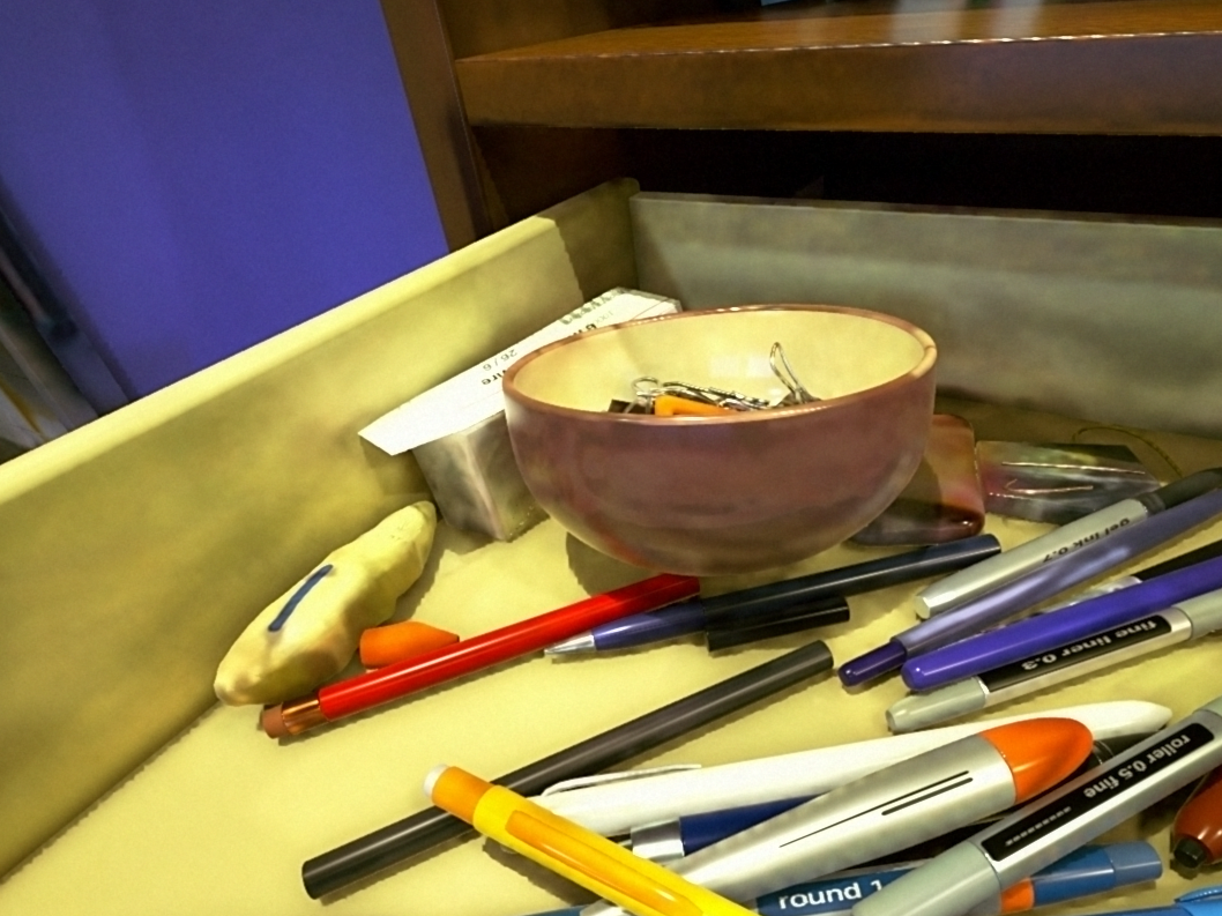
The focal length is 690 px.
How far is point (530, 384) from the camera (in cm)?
19.5
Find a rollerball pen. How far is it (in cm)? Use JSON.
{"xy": [1114, 794], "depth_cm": 11.9}
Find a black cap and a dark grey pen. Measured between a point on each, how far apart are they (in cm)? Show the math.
Black cap: at (805, 612), depth ≈ 17.6 cm
Dark grey pen: at (811, 664), depth ≈ 16.4 cm
Difference across the image ≈ 1.1 cm
Depth difference = 17.6 - 16.4 = 1.2 cm
Distance = sqrt(difference across the image^2 + depth difference^2) = sqrt(1.1^2 + 1.2^2) = 1.6 cm
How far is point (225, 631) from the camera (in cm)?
17.7
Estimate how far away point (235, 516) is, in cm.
17.2
